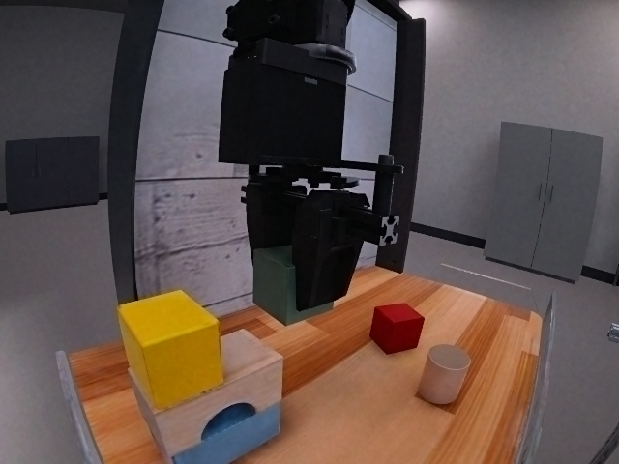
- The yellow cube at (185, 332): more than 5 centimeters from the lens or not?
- Yes.
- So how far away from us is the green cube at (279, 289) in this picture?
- Approximately 13.4 centimeters.
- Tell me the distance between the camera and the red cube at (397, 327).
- I'd say 21.9 centimeters.
